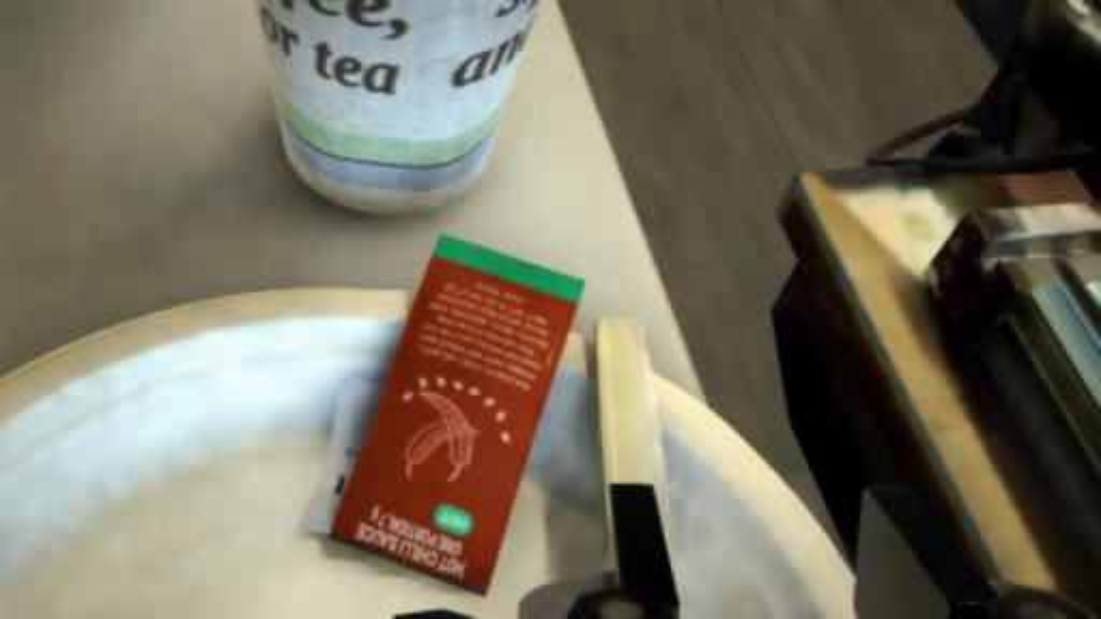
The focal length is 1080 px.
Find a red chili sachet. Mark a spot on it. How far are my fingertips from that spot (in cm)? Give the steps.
Where the fingertips would meet: at (752, 545), depth ≈ 16.5 cm
Red chili sachet: at (465, 480), depth ≈ 23.8 cm
Forward = object depth − fingertip depth = 23.8 − 16.5 = 7.3 cm
Right of the fingertips ≈ -5.0 cm
Down from the fingertips ≈ 0.2 cm
Total distance = √(forward² + right² + down²) = √(7.3² + (-5.0)² + 0.2²) = 8.9 cm
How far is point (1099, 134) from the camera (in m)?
0.40
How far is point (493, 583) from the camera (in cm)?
23.7
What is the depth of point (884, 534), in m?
0.15
